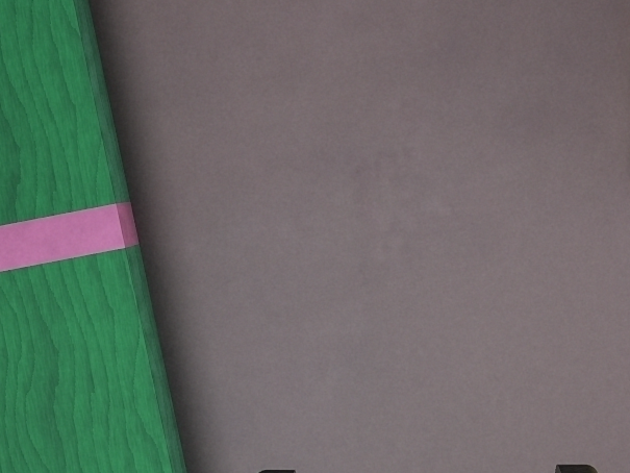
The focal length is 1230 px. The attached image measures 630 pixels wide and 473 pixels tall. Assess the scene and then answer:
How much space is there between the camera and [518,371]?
1.318 feet

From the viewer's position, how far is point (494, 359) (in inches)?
15.83

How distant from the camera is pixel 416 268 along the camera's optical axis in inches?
15.84

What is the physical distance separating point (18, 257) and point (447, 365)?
0.142m

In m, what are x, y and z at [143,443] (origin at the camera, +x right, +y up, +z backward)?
(-0.054, -0.066, -0.391)

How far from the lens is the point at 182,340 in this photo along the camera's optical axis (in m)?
0.409

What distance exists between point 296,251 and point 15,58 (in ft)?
0.349

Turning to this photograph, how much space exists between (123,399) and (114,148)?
0.263 ft

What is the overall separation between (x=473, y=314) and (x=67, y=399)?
133 millimetres

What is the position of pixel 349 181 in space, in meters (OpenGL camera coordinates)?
(0.011, 0.018, -0.402)

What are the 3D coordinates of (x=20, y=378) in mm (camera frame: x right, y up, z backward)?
(-93, -45, -393)

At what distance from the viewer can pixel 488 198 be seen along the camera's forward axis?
1.310 feet

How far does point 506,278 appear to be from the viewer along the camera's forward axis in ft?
1.313

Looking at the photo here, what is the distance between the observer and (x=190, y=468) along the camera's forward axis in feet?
1.350

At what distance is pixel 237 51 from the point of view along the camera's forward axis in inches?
15.84

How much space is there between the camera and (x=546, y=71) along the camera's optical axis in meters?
0.396

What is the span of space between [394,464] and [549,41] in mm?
148

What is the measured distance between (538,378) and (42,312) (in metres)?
0.162
